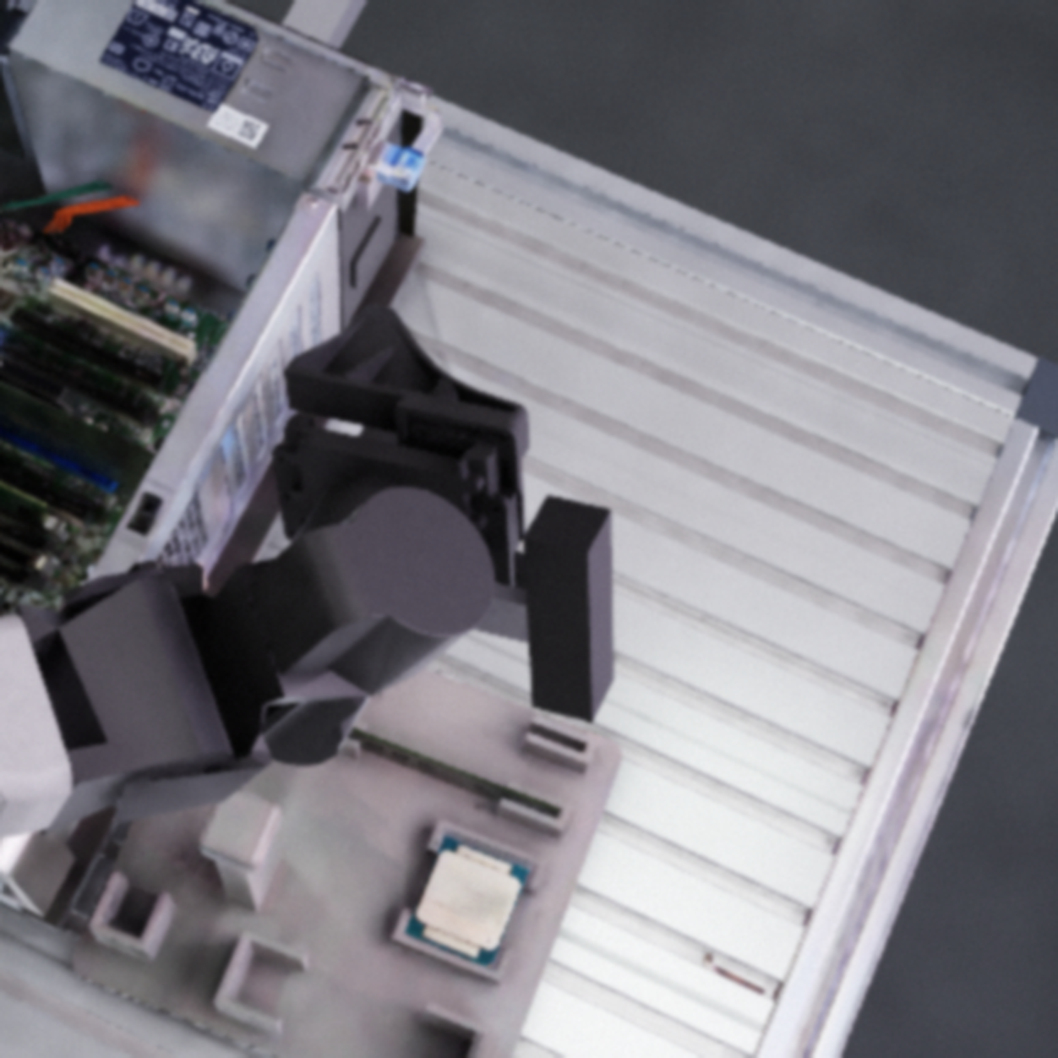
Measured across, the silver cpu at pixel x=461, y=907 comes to 4.5 cm.
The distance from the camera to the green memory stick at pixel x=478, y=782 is 106.2 cm.
